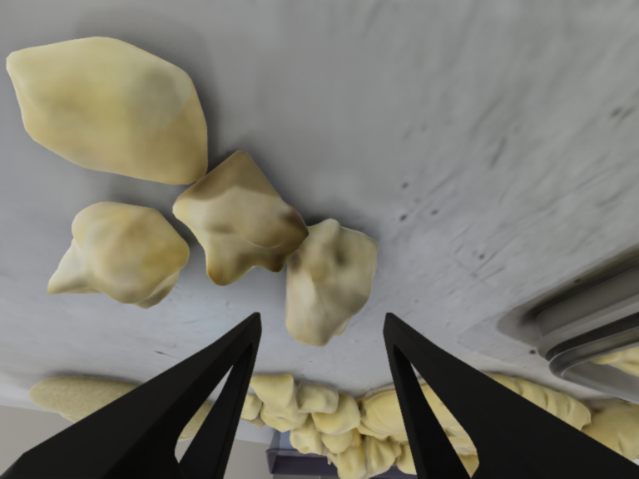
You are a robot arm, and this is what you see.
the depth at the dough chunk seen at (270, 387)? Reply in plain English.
Depth: 25.2 cm.

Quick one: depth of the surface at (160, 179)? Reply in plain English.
I'd say 7.7 cm.

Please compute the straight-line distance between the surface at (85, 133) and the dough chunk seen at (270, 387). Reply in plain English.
28.9 cm

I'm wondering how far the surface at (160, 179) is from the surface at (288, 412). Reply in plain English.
Around 29.0 cm.

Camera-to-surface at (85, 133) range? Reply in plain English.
6.5 cm or so.

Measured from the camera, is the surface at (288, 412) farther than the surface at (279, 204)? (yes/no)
Yes.

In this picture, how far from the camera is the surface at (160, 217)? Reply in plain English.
Roughly 11.6 cm from the viewpoint.

